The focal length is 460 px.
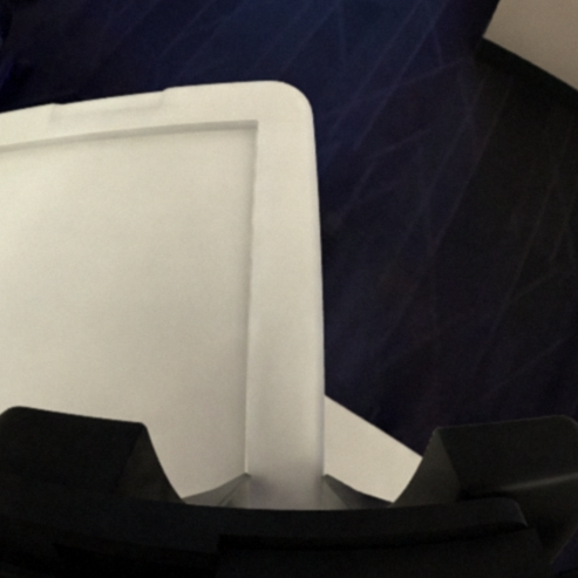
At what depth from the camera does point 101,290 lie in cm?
17.5

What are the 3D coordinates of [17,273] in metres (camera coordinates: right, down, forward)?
(-0.122, -0.005, 0.180)

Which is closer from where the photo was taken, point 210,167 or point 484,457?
point 484,457

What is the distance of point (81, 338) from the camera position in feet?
0.560

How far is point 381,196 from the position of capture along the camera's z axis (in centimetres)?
112.6

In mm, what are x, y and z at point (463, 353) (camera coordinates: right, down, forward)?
(419, 160, 1038)

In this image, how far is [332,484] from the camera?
0.412 feet

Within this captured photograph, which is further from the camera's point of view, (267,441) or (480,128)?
(480,128)

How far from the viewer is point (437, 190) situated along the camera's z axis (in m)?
1.123

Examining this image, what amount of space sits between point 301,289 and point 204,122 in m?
0.085

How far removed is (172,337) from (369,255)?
965mm

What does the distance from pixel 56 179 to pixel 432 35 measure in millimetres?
1394

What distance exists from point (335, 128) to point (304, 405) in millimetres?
1128

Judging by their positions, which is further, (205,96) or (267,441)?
(205,96)

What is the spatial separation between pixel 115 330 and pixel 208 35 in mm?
1371

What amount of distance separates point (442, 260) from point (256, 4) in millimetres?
1009

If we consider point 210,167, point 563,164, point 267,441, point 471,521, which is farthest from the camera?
point 563,164

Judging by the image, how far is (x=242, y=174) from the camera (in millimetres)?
184

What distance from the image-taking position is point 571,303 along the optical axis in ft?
3.430

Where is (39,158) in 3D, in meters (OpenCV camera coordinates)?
(-0.123, -0.062, 0.194)

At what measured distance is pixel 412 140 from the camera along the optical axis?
3.790 feet

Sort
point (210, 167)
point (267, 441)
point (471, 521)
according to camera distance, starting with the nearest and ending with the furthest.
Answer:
point (471, 521) < point (267, 441) < point (210, 167)

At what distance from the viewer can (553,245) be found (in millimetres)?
1078
